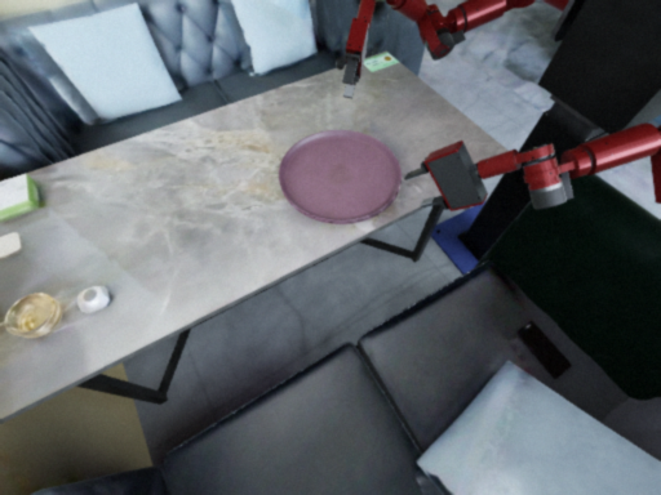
Checking: how far is the amber glass bowl at (27,316) from my camera right now?
73.8 centimetres
distance camera the point at (47,34)
125.9 centimetres
Depth order question: does the light blue cushion at (129,68) come after the black phone at (551,362) going away from the camera? Return a boolean.
true
i need the depth for the purple round dish at (325,169)
96.0 centimetres
